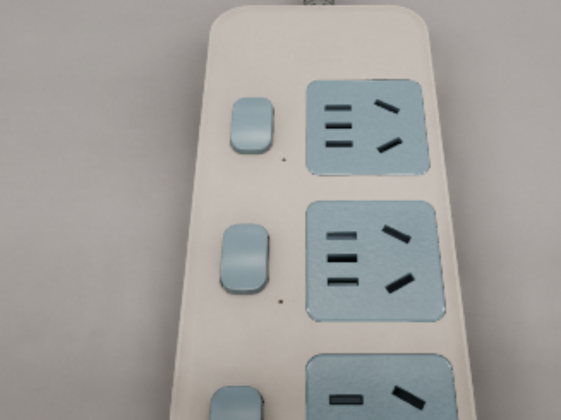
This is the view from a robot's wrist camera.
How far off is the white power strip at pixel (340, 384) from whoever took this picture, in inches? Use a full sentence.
The z-distance from the camera to the white power strip at pixel (340, 384) is 6.4 in.
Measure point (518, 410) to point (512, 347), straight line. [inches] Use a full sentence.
Between point (518, 410) and point (512, 347), the distance is 0.7 in.
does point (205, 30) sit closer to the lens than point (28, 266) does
no
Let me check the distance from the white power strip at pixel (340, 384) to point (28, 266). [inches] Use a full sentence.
The distance separating the white power strip at pixel (340, 384) and point (28, 266) is roughly 4.1 in.
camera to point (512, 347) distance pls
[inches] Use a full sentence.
The depth at point (512, 347) is 7.7 in.
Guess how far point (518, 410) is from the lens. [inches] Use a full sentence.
The depth at point (518, 410) is 7.4 in.
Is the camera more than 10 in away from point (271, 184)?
no
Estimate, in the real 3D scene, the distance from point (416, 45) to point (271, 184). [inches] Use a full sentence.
The distance separating point (416, 45) and point (271, 184) is roughly 2.6 in.
